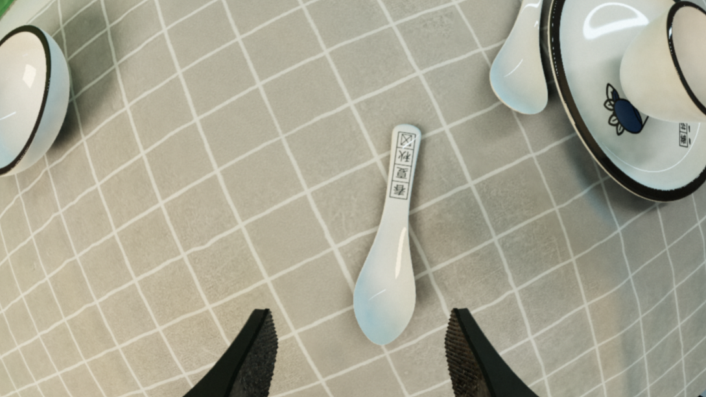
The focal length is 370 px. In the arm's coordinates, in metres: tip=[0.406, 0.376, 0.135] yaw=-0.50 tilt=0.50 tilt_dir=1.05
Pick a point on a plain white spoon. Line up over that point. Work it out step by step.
Plain white spoon: at (509, 78)
Where the gripper would land: (361, 279)
Offset right in the image ≈ 0.095 m
Offset up in the image ≈ 0.127 m
Image right, in the arm's axes = (cos(yaw), sin(yaw)) = (cos(-0.50), sin(-0.50)) = (0.878, -0.479)
Image up, in the arm's axes = (-sin(yaw), cos(yaw)) = (0.479, 0.878)
Move = offset right × image right + offset up × image up = 0.095 × (0.878, -0.479) + 0.127 × (0.479, 0.878) = (0.144, 0.066) m
Target = tip + move = (0.406, 0.376) + (0.144, 0.066) = (0.550, 0.442) m
Length of the move = √(0.144² + 0.066²) = 0.158 m
Lined up to begin with (within 0.02 m)? 0.158 ≥ 0.02, so no
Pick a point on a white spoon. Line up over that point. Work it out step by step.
White spoon: at (378, 310)
Where the gripper would land: (361, 279)
Offset right in the image ≈ 0.010 m
Offset up in the image ≈ -0.018 m
Image right, in the arm's axes = (cos(yaw), sin(yaw)) = (cos(-0.50), sin(-0.50)) = (0.878, -0.479)
Image up, in the arm's axes = (-sin(yaw), cos(yaw)) = (0.479, 0.878)
Move = offset right × image right + offset up × image up = 0.010 × (0.878, -0.479) + (-0.018) × (0.479, 0.878) = (0.000, -0.021) m
Target = tip + move = (0.406, 0.376) + (0.000, -0.021) = (0.406, 0.355) m
Length of the move = √(0.000² + (-0.021)²) = 0.021 m
Lined up to begin with (within 0.02 m)? 0.021 ≥ 0.02, so no
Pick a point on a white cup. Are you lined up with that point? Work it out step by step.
White cup: at (694, 69)
Where the gripper would land: (361, 279)
Offset right in the image ≈ 0.234 m
Offset up in the image ≈ 0.145 m
Image right, in the arm's axes = (cos(yaw), sin(yaw)) = (cos(-0.50), sin(-0.50)) = (0.878, -0.479)
Image up, in the arm's axes = (-sin(yaw), cos(yaw)) = (0.479, 0.878)
Move = offset right × image right + offset up × image up = 0.234 × (0.878, -0.479) + 0.145 × (0.479, 0.878) = (0.275, 0.015) m
Target = tip + move = (0.406, 0.376) + (0.275, 0.015) = (0.681, 0.391) m
Length of the move = √(0.275² + 0.015²) = 0.275 m
Lined up (within 0.02 m)? 0.275 ≥ 0.02, so no
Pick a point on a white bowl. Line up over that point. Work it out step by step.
White bowl: at (26, 108)
Where the gripper would land: (361, 279)
Offset right in the image ≈ -0.281 m
Offset up in the image ≈ 0.129 m
Image right, in the arm's axes = (cos(yaw), sin(yaw)) = (cos(-0.50), sin(-0.50)) = (0.878, -0.479)
Image up, in the arm's axes = (-sin(yaw), cos(yaw)) = (0.479, 0.878)
Move = offset right × image right + offset up × image up = -0.281 × (0.878, -0.479) + 0.129 × (0.479, 0.878) = (-0.185, 0.248) m
Target = tip + move = (0.406, 0.376) + (-0.185, 0.248) = (0.221, 0.624) m
Length of the move = √((-0.185)² + 0.248²) = 0.309 m
Lined up to begin with (within 0.02 m)? 0.309 ≥ 0.02, so no
